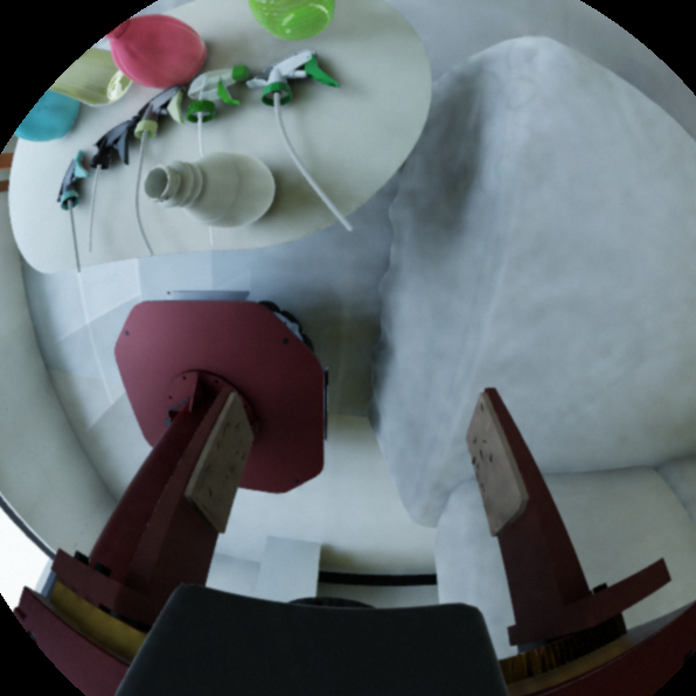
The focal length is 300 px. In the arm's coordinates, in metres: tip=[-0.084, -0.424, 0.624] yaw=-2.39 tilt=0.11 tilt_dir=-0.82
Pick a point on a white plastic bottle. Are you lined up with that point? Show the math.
White plastic bottle: pixel (204, 190)
Going straight down, the gripper lands at: (367, 241)
Offset right in the image ≈ -0.118 m
Offset up in the image ≈ 0.093 m
Image right, in the arm's axes = (cos(yaw), sin(yaw)) = (cos(-2.39), sin(-2.39)) = (-0.731, -0.683)
Image up, in the arm's axes = (-sin(yaw), cos(yaw)) = (0.683, -0.731)
Move = offset right × image right + offset up × image up = -0.118 × (-0.731, -0.683) + 0.093 × (0.683, -0.731) = (0.150, 0.013) m
Goal = tip + move = (-0.084, -0.424) + (0.150, 0.013) = (0.066, -0.411) m
Distance to move = √(0.150² + 0.013²) = 0.151 m
Lined up (within 0.02 m)? 0.151 ≥ 0.02, so no
